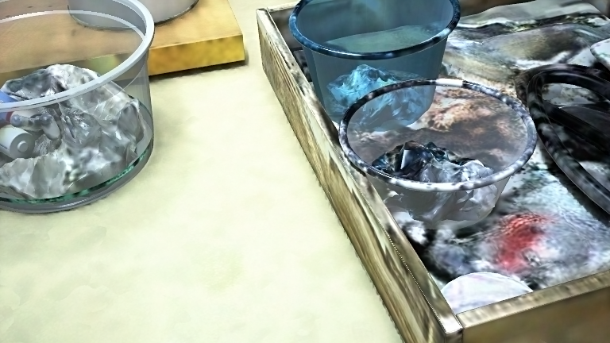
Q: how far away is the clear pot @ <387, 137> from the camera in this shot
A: 335 millimeters
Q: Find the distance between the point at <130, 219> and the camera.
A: 333 millimeters
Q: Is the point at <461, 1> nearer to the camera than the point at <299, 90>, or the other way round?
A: the point at <299, 90>
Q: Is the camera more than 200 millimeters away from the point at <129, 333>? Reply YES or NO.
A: YES
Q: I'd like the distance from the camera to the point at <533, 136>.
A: 288 millimeters
